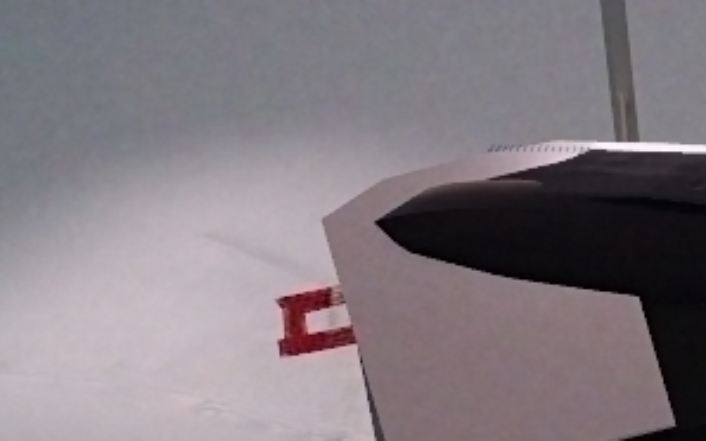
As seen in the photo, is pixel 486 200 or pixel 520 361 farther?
pixel 486 200

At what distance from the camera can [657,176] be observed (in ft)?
5.602

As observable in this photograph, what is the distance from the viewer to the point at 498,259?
66.11 inches

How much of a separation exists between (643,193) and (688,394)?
0.832 ft

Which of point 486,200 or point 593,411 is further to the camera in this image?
point 486,200

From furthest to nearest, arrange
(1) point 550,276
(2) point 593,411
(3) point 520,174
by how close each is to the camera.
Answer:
(3) point 520,174 → (1) point 550,276 → (2) point 593,411

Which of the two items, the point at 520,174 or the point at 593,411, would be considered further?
the point at 520,174

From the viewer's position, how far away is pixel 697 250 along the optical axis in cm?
161.2

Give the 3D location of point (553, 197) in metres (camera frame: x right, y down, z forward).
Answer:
(0.178, -0.020, 1.726)

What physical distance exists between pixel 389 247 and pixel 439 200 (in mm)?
68

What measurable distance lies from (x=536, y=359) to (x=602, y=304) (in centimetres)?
9.1

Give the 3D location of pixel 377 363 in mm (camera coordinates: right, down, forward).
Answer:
(20, 117, 1591)

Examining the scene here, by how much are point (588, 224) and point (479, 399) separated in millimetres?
231

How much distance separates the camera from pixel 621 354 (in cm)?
154.1

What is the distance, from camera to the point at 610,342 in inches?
61.36

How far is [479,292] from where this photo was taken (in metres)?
1.660

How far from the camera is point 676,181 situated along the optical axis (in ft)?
5.545

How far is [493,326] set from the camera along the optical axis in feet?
5.283

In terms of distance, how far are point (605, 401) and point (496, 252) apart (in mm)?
236

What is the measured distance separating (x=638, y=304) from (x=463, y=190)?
0.248 m

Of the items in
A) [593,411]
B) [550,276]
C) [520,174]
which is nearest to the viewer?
[593,411]

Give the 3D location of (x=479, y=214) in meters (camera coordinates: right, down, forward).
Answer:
(0.113, -0.005, 1.729)

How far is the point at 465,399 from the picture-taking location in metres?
1.525
